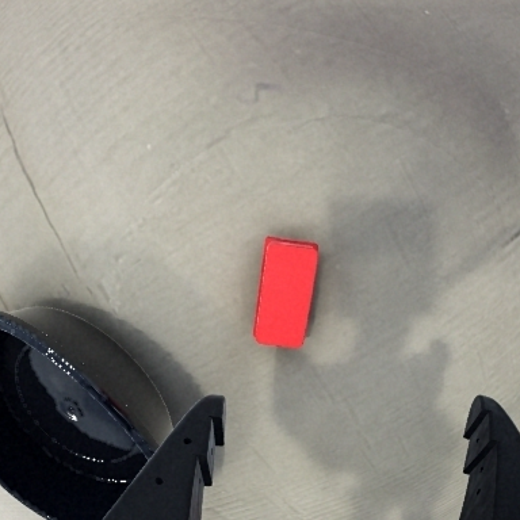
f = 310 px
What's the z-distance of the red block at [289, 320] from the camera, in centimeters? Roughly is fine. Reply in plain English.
The z-distance from the camera to the red block at [289, 320] is 11 cm.
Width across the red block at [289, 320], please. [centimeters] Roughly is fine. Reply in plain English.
In reality, the red block at [289, 320] is 2 cm wide.
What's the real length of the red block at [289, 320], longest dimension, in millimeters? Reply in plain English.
The actual length of the red block at [289, 320] is close to 39 mm.
